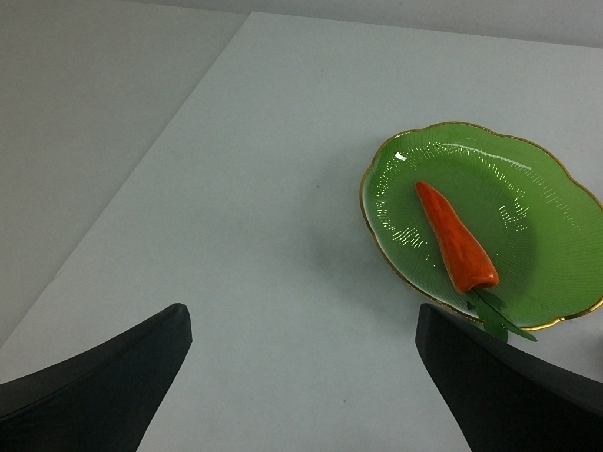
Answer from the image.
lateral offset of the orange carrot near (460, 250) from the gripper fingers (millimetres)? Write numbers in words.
one hundred fifty-two millimetres to the right
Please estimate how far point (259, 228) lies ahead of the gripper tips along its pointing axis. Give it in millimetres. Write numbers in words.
one hundred ninety-two millimetres
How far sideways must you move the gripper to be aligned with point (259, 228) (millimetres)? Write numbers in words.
fifty-six millimetres to the left
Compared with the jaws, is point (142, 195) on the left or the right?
left
